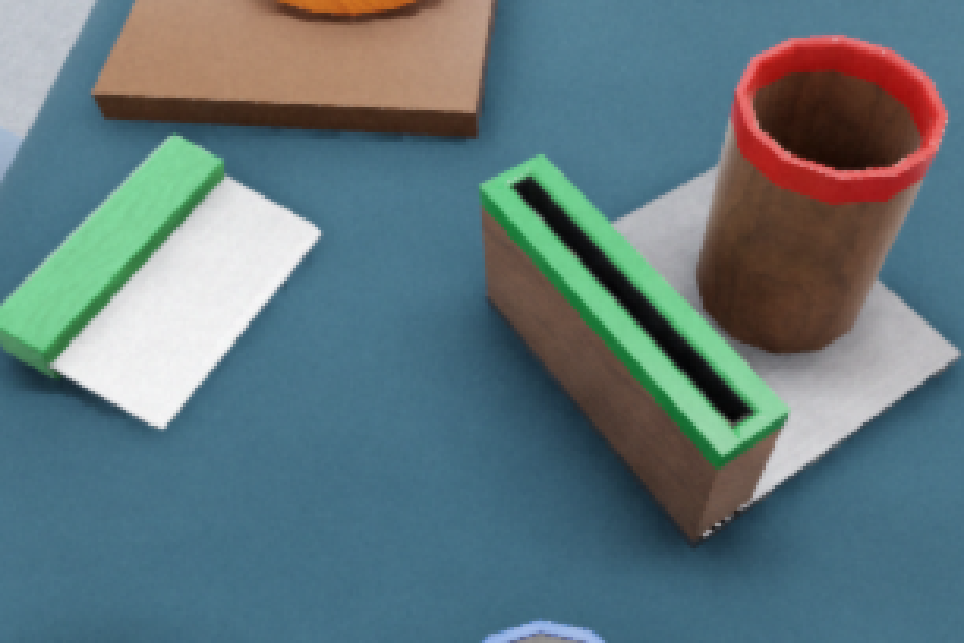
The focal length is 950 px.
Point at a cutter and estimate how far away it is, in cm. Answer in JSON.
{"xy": [99, 332], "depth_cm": 32.3}
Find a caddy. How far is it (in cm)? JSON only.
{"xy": [694, 345], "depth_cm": 26.0}
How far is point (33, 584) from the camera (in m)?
0.285
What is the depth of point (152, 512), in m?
0.298
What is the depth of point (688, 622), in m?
0.280
